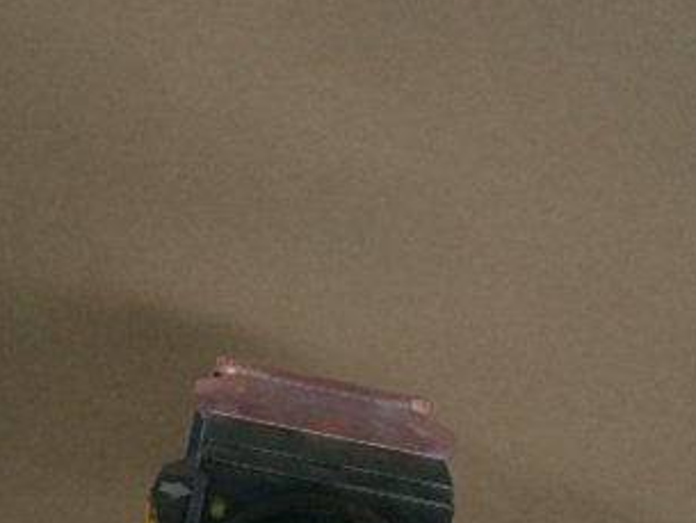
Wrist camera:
the spot at column 313, row 446 camera depth - 18.9 cm
the spot at column 74, row 192 depth (from camera) - 26.8 cm
the spot at column 432, row 69 distance from the spot at column 85, row 231 - 6.9 cm
the spot at column 325, row 106 range from camera - 26.4 cm
distance camera to the spot at column 341, row 149 - 26.6 cm
the spot at column 85, row 231 camera distance - 27.0 cm
distance from the spot at column 537, row 476 to the spot at column 74, row 192 - 9.9 cm
the spot at column 432, row 69 depth value - 26.2 cm
